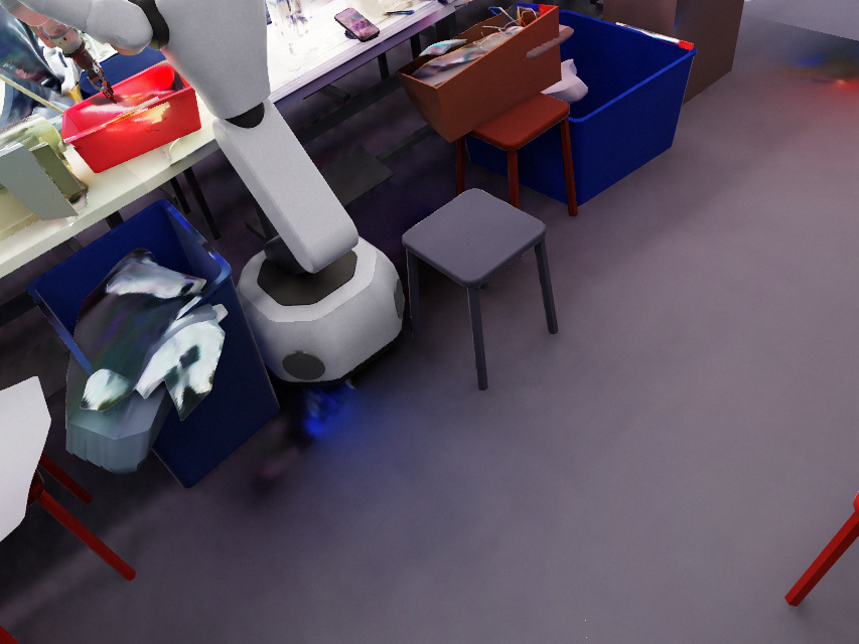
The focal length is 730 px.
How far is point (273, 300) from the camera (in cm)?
233.8
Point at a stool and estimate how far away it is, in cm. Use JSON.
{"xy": [508, 127], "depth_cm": 241.6}
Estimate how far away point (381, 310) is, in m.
2.33
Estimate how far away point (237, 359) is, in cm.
213.7
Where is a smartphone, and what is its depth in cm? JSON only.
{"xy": [363, 28], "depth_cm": 245.3}
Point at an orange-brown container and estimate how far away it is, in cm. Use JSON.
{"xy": [461, 107], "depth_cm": 235.9}
